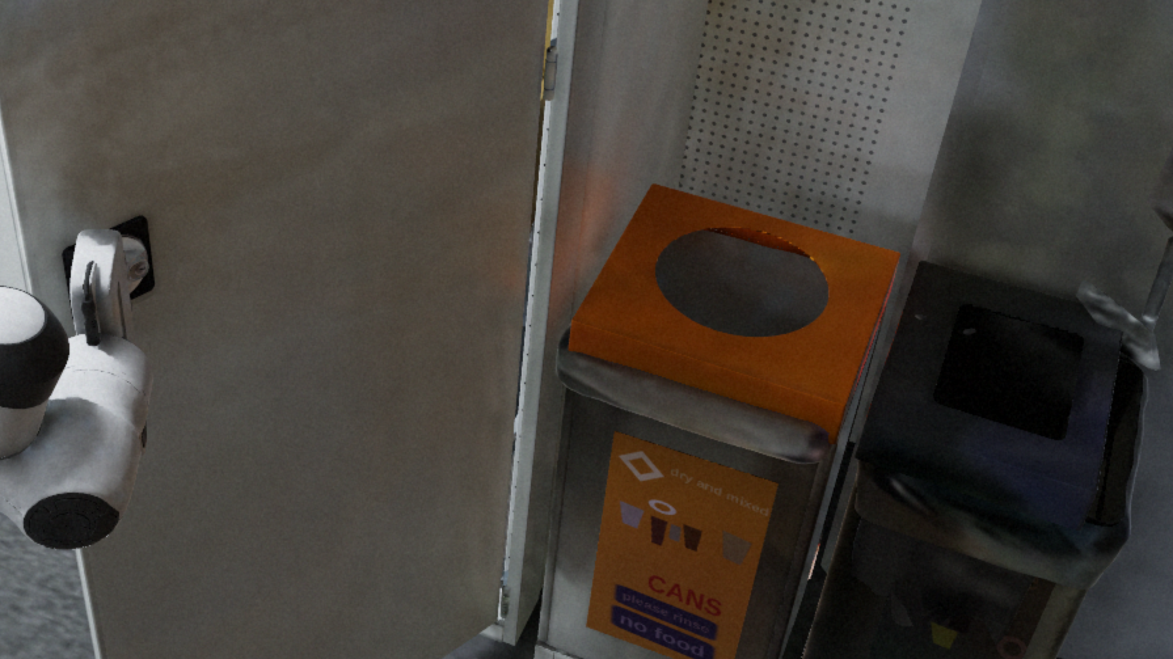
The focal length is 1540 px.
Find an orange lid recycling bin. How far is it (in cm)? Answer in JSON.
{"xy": [734, 536], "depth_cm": 197.4}
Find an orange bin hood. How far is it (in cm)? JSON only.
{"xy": [763, 374], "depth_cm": 179.9}
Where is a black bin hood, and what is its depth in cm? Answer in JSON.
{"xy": [1005, 453], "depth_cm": 170.5}
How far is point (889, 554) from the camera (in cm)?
187.4
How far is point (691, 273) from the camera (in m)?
2.118
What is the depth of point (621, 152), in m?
2.043
